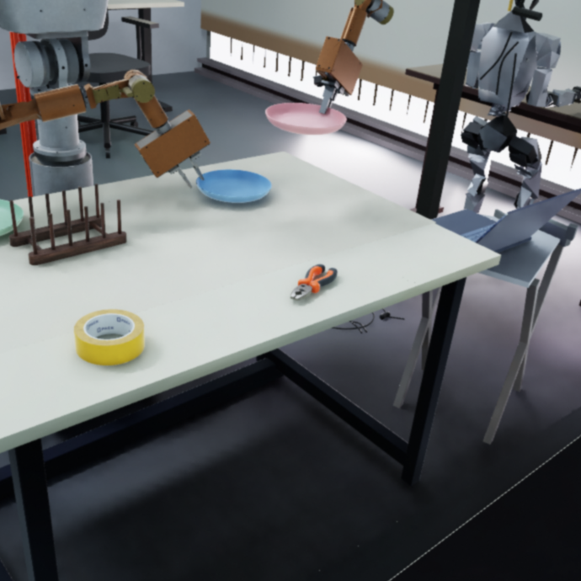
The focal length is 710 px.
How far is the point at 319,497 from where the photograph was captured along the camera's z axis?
1.942m

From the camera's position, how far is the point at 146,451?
204.3 centimetres

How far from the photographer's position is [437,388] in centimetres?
185.5

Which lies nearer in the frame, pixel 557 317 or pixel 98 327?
pixel 98 327

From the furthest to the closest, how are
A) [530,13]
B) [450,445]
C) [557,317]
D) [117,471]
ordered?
1. [557,317]
2. [530,13]
3. [450,445]
4. [117,471]

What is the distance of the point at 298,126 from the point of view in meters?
1.602

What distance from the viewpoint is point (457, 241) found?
5.511ft

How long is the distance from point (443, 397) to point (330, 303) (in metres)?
1.151

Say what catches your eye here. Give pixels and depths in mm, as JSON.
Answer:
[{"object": "blue plate", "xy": [214, 186], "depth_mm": 1847}, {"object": "yellow tape roll", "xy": [108, 352], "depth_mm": 1128}, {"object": "wooden dish rack", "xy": [18, 240], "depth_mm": 1471}, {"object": "laptop", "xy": [521, 221], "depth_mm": 1859}, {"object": "pink plate", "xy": [310, 116], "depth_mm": 1754}]

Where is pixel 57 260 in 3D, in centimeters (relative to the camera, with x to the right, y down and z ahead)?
(-47.3, -6.1, 143.8)

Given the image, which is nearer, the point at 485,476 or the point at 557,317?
the point at 485,476

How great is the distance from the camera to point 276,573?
1.712m

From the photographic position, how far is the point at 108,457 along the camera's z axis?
6.593 ft

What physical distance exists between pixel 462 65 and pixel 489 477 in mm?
1457

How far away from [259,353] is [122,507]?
858 mm

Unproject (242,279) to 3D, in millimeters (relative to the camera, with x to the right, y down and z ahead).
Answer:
(-96, -23, 1432)

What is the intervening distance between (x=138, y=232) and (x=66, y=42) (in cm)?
57.5

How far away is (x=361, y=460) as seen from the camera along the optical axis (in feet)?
6.839
